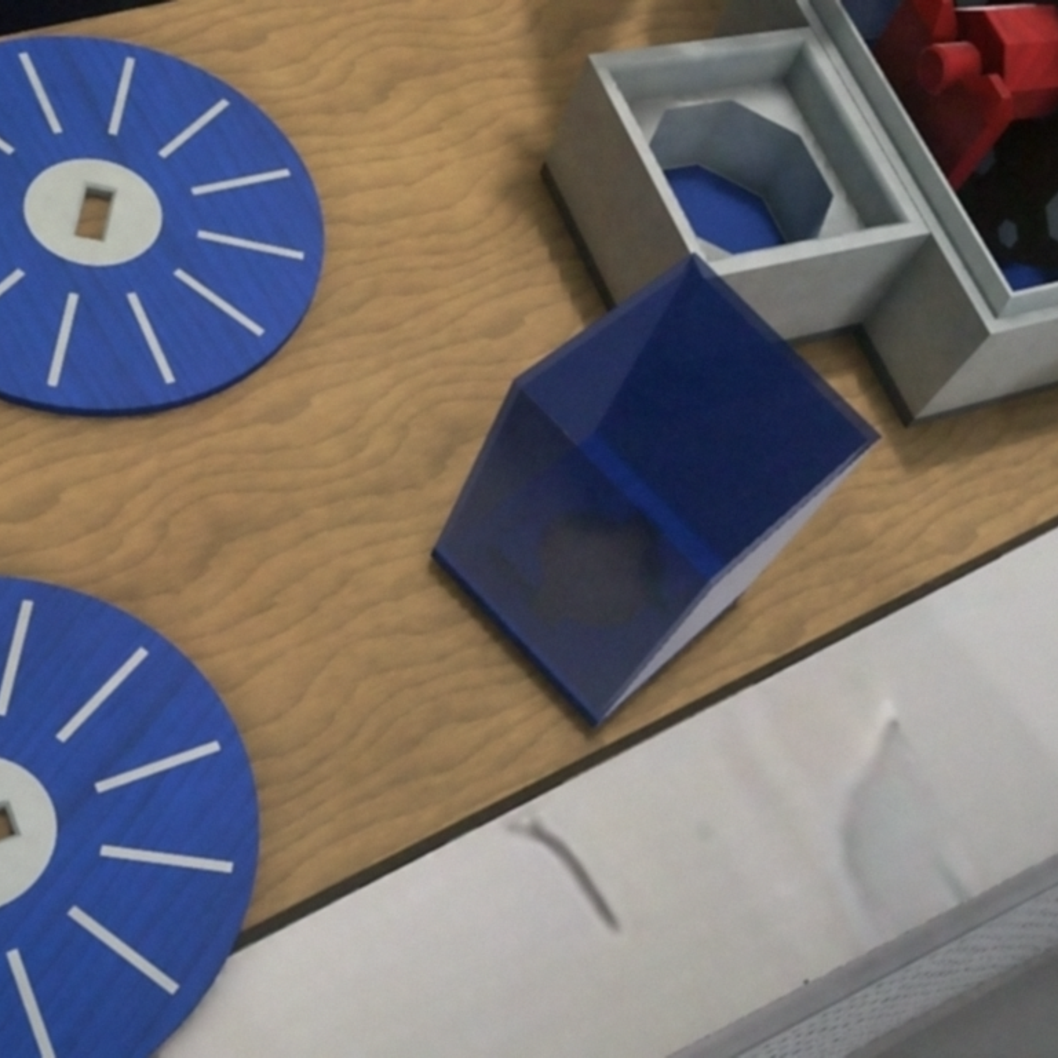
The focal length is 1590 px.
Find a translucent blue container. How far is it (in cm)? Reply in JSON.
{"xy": [626, 524], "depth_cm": 30.8}
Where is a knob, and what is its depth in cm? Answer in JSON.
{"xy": [999, 32], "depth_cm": 39.9}
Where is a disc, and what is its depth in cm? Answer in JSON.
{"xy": [159, 325], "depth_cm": 37.7}
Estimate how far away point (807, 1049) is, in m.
0.273
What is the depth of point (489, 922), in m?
0.340
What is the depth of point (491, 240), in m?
0.424
